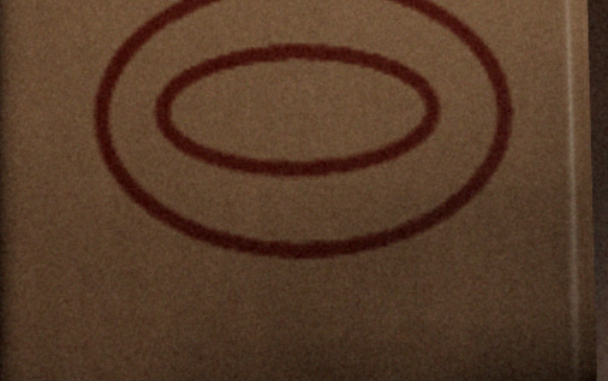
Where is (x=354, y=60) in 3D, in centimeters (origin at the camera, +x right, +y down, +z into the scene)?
(0.2, -0.6, 5.7)

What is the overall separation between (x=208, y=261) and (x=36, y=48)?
1.3 centimetres

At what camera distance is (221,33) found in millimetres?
57

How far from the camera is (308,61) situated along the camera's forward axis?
0.057m

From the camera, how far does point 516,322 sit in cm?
5.6

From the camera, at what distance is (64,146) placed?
0.187 feet

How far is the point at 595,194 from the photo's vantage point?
117 millimetres

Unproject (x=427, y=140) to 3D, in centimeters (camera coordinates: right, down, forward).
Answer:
(0.6, -0.2, 5.7)

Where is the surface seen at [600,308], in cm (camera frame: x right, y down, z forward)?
(3.0, 1.2, 11.7)

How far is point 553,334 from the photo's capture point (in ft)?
0.184

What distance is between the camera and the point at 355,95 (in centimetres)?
5.7

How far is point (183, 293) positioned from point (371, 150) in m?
0.011

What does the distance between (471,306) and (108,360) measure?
0.69 inches

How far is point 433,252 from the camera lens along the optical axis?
0.056 metres

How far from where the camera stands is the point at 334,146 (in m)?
0.057
